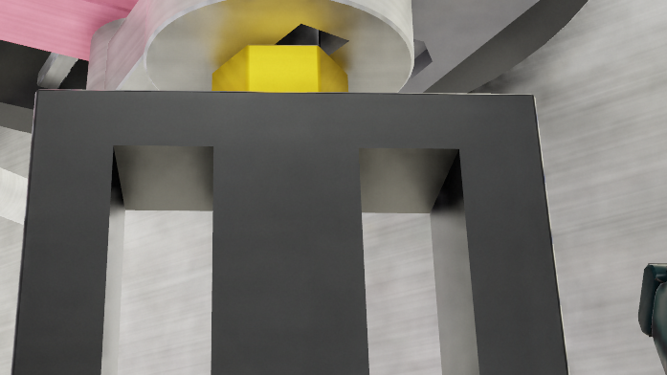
Vertically, in the tool's frame, how far is it from the tool tip's line to the black slotted block near <320, 144>? Answer in meters. 0.008 up
Is the surface at <132, 233> rightward of where the gripper currently is? Answer yes or no. no
Current distance from fingertips to the surface at <574, 290>? Answer in meters. Number only. 0.103
To aim at the surface at <406, 336>, where should the TCP go, across and up or down? Answer in meters. 0.032 to the right; 0.057 down
If we only count the gripper's forward direction, how far is the black slotted block near <320, 144> from the fingertips? Answer in meters. Number only. 0.013
Exercise: find the lateral displacement from the fingertips to the black slotted block near <320, 144>. Answer in meters. 0.008 to the right
